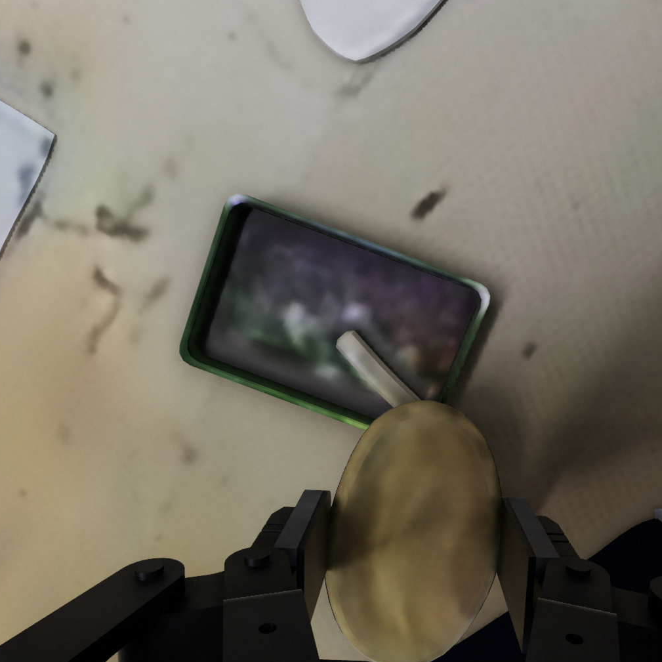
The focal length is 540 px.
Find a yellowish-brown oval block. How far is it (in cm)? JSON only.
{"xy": [400, 505], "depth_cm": 14.5}
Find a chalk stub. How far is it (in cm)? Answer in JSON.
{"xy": [345, 345], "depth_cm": 17.1}
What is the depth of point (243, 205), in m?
0.17
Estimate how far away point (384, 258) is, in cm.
17.4
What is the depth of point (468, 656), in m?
0.20
